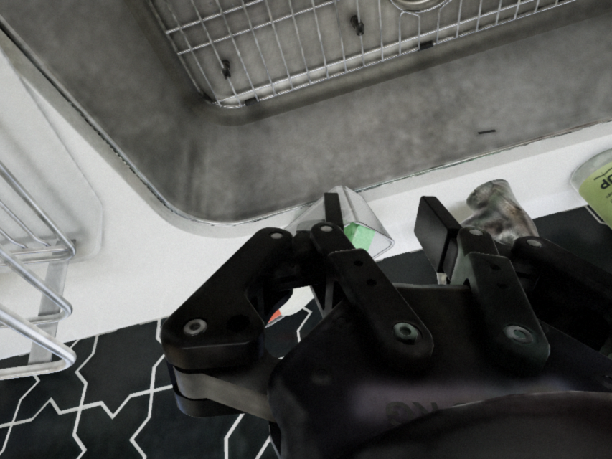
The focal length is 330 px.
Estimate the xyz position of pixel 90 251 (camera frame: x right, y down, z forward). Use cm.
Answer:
(-23.0, 2.4, 35.5)

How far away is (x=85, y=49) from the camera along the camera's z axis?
0.923 feet

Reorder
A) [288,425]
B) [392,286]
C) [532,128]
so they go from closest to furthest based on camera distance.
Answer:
1. [288,425]
2. [392,286]
3. [532,128]

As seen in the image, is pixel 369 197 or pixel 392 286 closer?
pixel 392 286

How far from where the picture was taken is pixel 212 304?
8.4cm

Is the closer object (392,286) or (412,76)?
(392,286)

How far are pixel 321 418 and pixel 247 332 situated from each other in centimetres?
2.5

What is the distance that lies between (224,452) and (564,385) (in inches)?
16.41

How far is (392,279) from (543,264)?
1.163ft

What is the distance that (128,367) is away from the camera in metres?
0.476

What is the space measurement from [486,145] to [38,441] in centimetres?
68.8

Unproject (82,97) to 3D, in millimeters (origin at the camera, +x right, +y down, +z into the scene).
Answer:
(-179, -105, 265)

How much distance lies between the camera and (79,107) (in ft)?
0.855

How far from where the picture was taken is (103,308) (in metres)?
0.464

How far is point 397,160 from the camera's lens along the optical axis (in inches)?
15.52

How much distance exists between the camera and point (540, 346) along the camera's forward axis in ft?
0.223

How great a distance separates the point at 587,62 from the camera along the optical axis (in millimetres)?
410
